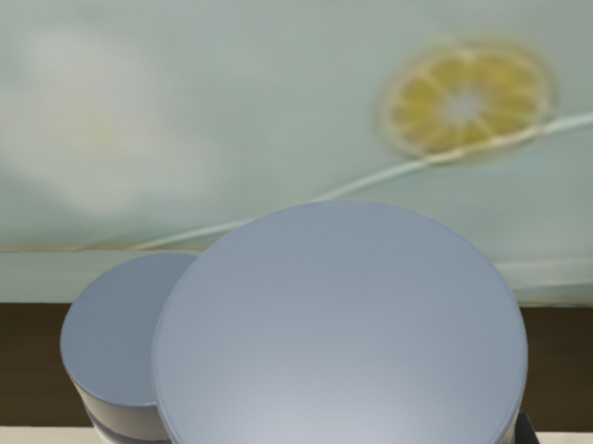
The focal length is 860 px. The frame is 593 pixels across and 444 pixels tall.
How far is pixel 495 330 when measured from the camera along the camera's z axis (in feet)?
0.382

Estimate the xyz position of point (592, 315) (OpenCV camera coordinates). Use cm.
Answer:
(14.0, 4.4, 40.3)

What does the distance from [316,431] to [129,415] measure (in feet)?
0.409

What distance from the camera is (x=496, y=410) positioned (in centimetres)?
10.9

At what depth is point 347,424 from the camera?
109mm

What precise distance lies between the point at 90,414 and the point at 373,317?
0.147m

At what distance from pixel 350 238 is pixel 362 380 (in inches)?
0.96

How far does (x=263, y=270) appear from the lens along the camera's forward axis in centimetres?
12.7

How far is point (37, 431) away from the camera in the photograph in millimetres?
341

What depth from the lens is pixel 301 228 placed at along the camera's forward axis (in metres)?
0.131

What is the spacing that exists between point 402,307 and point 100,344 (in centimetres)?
13.3

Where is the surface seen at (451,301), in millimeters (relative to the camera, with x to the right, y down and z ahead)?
(22, 11, 120)

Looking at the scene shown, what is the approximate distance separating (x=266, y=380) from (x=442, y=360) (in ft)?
0.078

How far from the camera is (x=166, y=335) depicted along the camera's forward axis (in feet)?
0.397

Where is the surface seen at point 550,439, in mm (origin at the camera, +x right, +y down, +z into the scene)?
(95, 81, 318)

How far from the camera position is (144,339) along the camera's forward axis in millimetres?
233

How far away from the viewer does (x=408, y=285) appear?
0.402ft

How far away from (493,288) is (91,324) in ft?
0.476
